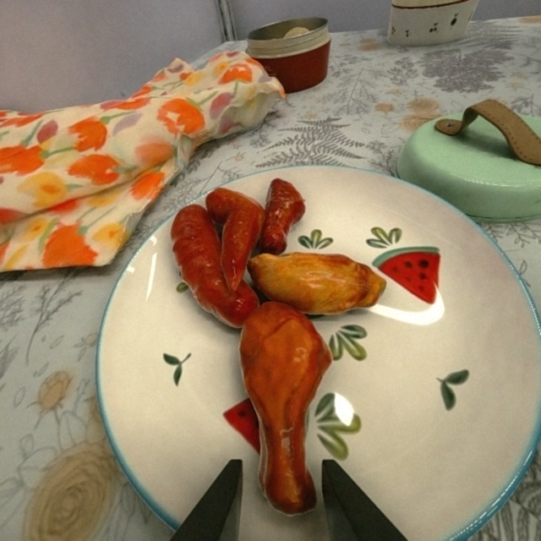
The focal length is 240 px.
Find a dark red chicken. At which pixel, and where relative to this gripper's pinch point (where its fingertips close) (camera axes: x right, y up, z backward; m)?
(286, 213), offset (0.007, 0.103, -0.074)

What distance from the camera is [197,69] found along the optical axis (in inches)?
18.82

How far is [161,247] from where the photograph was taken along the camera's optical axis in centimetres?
16.4

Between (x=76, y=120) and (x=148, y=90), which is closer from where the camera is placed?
(x=76, y=120)

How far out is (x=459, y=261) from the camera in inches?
5.08

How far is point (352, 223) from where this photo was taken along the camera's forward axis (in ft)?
0.54

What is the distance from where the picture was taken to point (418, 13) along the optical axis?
1.135ft

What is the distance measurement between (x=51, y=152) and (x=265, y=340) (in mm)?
259

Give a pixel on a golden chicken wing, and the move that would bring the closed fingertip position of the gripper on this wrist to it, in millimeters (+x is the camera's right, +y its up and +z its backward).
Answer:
(302, 281), offset (11, 62, -35)

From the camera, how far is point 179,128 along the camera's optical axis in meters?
0.24

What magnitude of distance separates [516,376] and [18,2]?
612 millimetres

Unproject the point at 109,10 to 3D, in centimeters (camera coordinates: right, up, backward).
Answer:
(-26.6, 43.0, -40.2)

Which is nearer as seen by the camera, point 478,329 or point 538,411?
point 538,411

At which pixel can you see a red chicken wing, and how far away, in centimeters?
[242,212], 14.3 centimeters

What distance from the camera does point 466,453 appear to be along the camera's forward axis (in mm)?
83

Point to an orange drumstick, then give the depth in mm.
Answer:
(290, 361), 90 mm

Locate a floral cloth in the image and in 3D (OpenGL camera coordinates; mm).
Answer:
[73, 188], at (-171, 71, -212)

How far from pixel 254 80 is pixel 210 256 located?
251mm

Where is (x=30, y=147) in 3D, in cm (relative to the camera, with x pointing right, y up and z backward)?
(-20.9, 10.7, -21.1)

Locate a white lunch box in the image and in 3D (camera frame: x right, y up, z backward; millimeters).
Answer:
(402, 32), at (203, 364, -372)

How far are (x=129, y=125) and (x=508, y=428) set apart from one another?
311 millimetres

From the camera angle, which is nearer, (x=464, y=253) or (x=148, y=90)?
(x=464, y=253)

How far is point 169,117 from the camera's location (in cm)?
23.4
